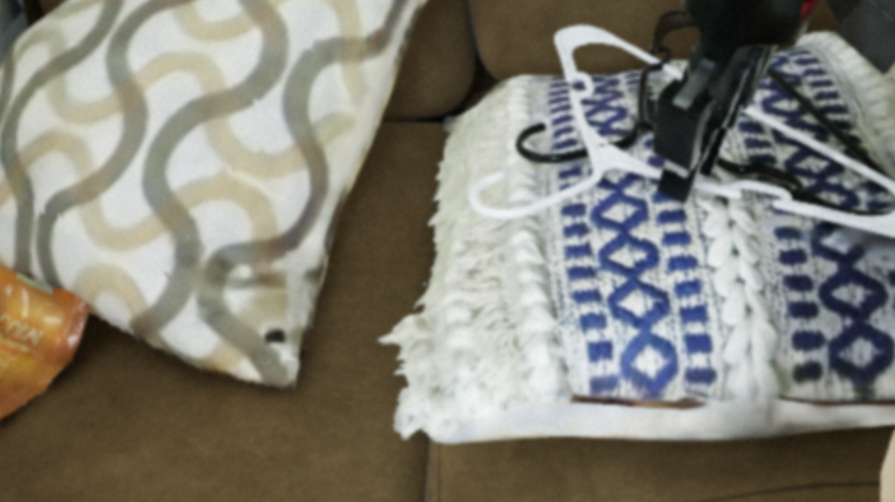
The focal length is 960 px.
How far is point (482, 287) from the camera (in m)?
0.628
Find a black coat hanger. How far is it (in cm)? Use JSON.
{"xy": [643, 124], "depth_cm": 72.8}
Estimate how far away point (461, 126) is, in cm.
94.3
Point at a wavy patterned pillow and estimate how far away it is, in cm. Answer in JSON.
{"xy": [229, 203], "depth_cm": 79.2}
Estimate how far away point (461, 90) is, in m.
1.112
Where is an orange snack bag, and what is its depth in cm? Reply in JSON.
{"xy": [21, 360], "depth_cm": 82.0}
